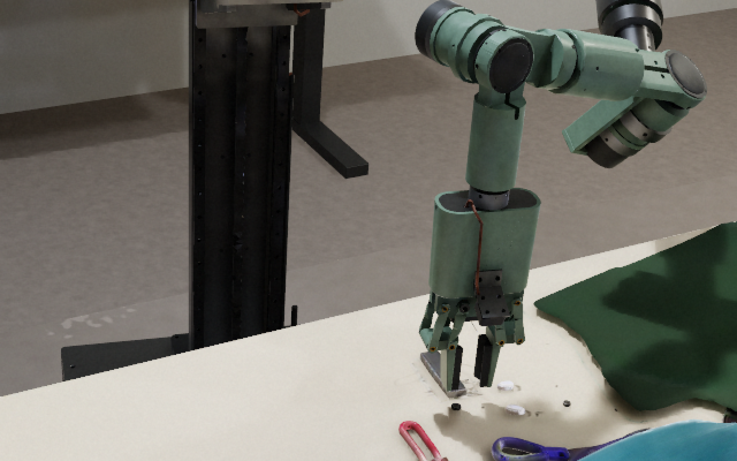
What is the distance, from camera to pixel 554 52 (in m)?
1.256

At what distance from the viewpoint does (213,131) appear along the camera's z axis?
6.520 ft

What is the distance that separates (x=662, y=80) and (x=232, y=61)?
760 millimetres

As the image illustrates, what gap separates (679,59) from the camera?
140.8cm

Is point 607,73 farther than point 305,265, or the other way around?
point 305,265

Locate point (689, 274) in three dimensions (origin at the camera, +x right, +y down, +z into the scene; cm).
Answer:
(38.2, 5.3, 160.9)

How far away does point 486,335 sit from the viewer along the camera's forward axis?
1342 mm

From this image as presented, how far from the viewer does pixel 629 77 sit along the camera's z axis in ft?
4.303

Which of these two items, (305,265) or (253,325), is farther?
(305,265)

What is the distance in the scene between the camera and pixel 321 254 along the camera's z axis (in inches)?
129.67

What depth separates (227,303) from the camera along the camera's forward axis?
7.021ft

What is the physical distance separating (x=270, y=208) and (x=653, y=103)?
0.792 m

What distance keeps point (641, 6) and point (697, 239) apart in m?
0.336

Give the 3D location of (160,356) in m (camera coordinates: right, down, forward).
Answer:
(-0.346, 0.210, 2.246)

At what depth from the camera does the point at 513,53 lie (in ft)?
3.845

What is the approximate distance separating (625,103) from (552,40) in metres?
0.182

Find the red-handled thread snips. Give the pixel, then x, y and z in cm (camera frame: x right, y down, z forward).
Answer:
(413,447), at (4.4, 20.8, 129.5)
